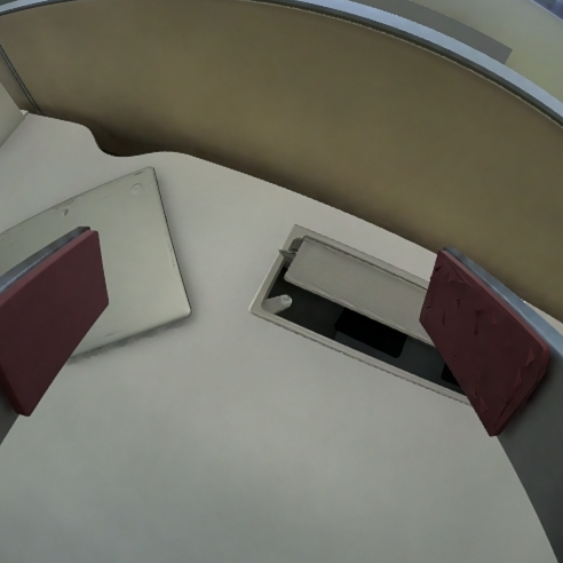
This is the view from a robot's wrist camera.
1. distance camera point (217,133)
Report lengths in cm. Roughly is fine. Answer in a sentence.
The camera is separated from point (217,133) by 47cm.
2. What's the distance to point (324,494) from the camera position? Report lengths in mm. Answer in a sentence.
In this image, the depth of point (324,494) is roughly 338mm.
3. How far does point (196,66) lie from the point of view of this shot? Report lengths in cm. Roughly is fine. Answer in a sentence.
Point (196,66) appears at a camera distance of 35cm.
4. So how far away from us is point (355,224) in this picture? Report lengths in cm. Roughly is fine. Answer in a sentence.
The depth of point (355,224) is 46cm.
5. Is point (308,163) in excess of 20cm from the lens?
yes
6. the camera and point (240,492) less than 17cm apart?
no
